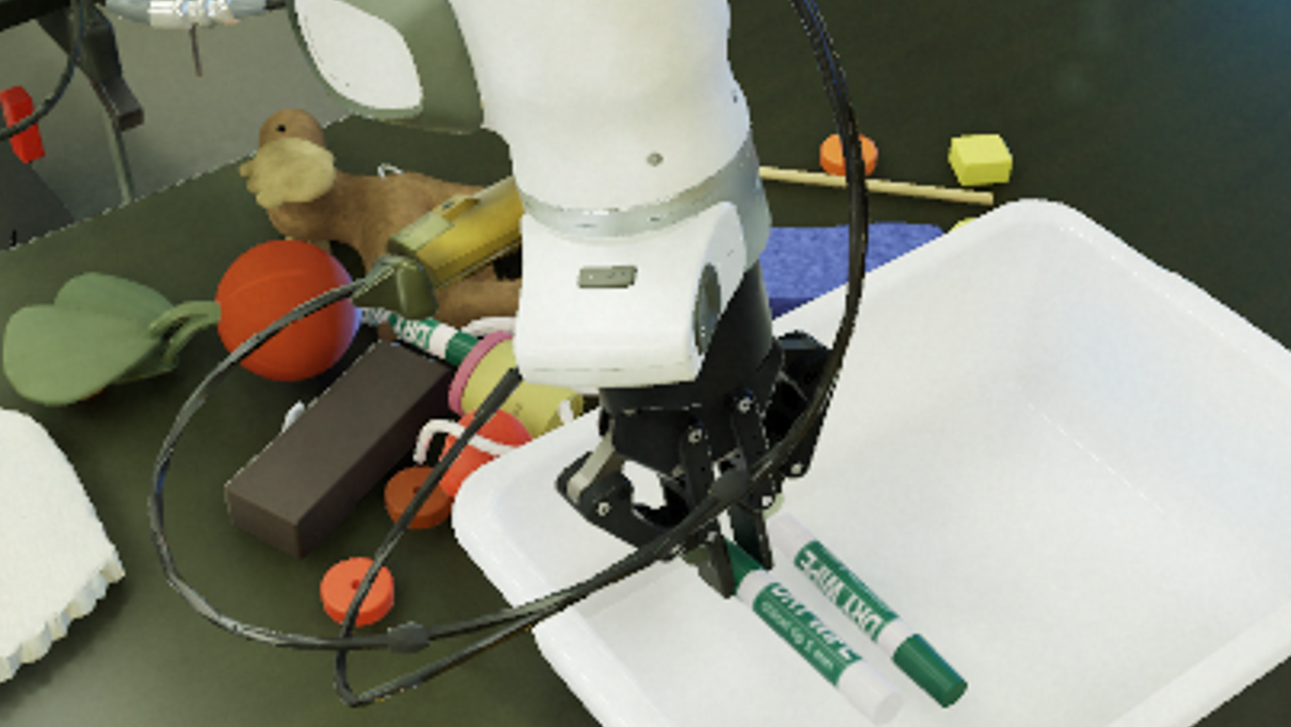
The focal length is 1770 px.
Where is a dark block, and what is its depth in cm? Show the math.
Pixel: (360, 446)
Edge pixels: (251, 534), (427, 358)
Size in pixels = sqrt((427 - 251)**2 + (534 - 358)**2) = 249 px
Actual size ~ 13.2 cm
Distance = focal length * actual size / size in pixels = 1770 * 13.2 / 249 = 93.8 cm
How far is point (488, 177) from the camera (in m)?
1.084
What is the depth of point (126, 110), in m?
1.131
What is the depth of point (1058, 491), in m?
0.891
